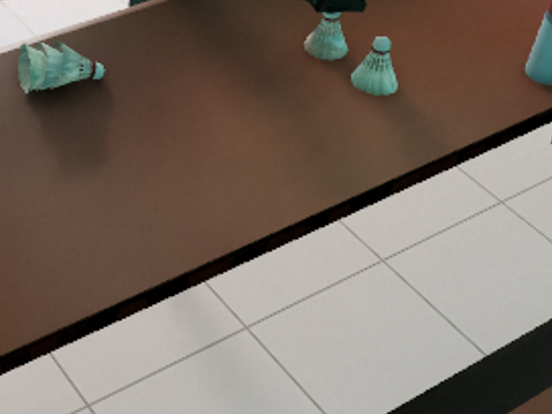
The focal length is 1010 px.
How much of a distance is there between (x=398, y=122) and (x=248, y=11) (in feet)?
1.031

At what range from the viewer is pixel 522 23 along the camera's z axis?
5.265 ft

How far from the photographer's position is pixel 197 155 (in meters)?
1.281

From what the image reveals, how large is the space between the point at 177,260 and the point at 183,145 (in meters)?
0.205

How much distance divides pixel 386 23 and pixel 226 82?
29.8 cm

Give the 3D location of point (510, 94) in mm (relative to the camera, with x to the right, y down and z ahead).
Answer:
(320, -155, 1464)

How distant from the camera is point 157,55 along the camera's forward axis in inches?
56.19

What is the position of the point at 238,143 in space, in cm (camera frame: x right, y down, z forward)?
(-4.9, -8.2, 130.9)

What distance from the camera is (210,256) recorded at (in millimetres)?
1154

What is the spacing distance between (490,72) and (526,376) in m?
0.897

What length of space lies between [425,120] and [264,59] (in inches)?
9.44

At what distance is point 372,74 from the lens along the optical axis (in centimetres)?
141.6

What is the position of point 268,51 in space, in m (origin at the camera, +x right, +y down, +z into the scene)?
(-0.011, -0.222, 1.468)

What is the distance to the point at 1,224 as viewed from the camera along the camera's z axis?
3.756 ft

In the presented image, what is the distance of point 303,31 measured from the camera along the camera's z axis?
1.517 m

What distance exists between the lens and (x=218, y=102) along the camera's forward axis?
1.366m

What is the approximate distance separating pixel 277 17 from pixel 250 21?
0.043 metres

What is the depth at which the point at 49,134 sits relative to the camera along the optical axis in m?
1.272
